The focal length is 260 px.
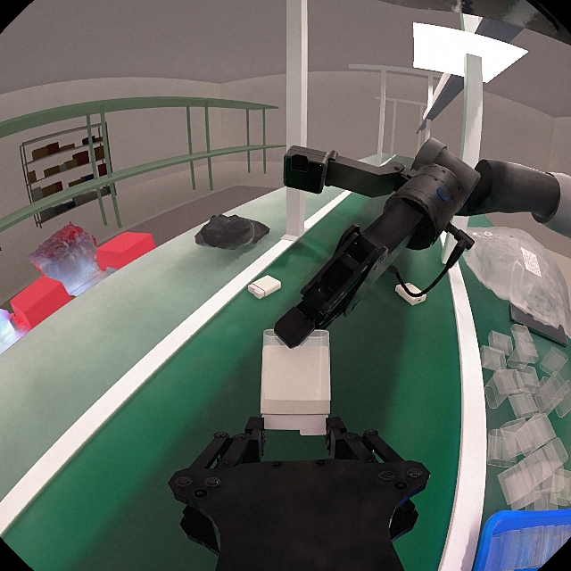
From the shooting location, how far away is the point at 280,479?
73mm

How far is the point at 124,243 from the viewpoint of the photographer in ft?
4.42

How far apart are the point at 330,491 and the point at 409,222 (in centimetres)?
18.1

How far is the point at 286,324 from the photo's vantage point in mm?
151

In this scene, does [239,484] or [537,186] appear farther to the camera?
[537,186]

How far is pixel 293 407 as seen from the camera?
13.6cm

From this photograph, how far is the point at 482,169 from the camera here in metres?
0.23

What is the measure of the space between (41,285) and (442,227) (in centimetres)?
162.2

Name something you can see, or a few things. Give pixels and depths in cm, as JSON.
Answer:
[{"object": "dark grey slab", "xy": [558, 339], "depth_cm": 31.8}, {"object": "loose clear case", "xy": [520, 434], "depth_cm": 18.0}, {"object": "rounded rectangular block", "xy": [279, 362], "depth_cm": 14.8}, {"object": "white component", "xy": [303, 420], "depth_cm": 13.3}]

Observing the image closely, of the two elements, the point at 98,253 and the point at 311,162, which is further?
the point at 98,253

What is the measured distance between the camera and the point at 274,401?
13.8cm

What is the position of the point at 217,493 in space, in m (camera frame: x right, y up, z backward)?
(-0.022, -0.066, -0.063)

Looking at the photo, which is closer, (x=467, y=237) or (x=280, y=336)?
(x=280, y=336)

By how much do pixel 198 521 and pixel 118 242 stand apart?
5.483 ft

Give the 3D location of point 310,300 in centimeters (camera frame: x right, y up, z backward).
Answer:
(1.4, -0.8, -14.8)

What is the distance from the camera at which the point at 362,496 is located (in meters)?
0.06

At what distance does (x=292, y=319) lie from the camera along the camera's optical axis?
0.15 meters

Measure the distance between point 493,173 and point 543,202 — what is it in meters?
0.09
